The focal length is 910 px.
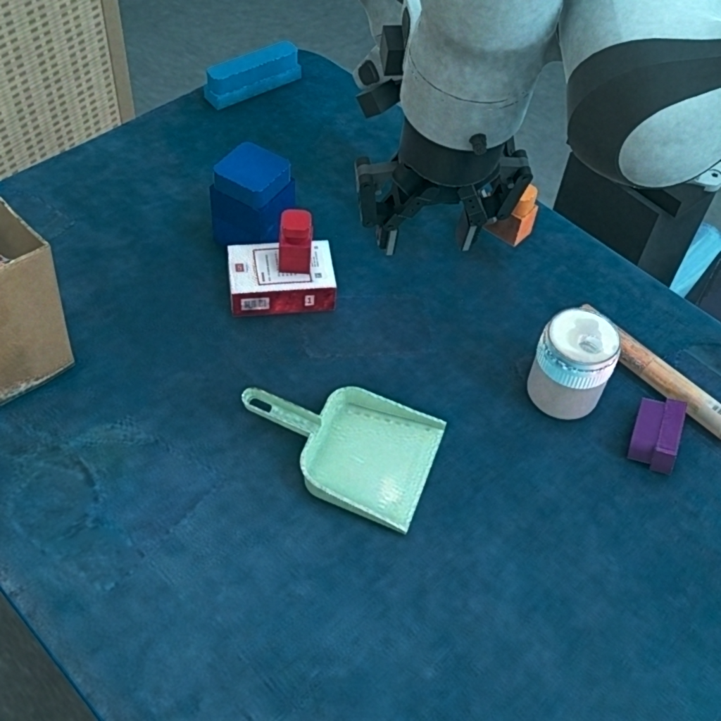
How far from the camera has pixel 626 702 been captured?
709 millimetres

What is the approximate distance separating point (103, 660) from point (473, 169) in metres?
0.463

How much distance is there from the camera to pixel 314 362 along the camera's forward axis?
897mm

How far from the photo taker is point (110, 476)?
2.632 ft

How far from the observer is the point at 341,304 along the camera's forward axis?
0.947 meters

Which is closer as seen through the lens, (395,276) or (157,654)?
(157,654)

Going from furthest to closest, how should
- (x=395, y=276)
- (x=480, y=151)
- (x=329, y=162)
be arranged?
1. (x=329, y=162)
2. (x=395, y=276)
3. (x=480, y=151)

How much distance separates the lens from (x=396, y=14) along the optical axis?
858 mm

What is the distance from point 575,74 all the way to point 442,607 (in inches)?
17.19

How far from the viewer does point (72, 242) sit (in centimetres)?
97.6

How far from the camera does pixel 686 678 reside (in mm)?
724

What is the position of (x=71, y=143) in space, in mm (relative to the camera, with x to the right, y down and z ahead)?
(-520, -390, 1639)

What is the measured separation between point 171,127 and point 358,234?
285 millimetres

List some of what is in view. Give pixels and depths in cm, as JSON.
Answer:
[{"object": "purple block", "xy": [650, 446], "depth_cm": 82.9}, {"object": "light green dustpan", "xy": [372, 431], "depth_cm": 84.9}, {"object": "blue block", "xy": [260, 73], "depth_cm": 114.0}, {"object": "jar", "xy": [552, 395], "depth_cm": 85.0}]

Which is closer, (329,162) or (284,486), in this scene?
(284,486)

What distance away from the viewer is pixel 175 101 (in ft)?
3.741

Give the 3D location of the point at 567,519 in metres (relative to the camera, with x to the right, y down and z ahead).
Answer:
(0.184, 0.141, 0.807)

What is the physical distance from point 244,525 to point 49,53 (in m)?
1.044
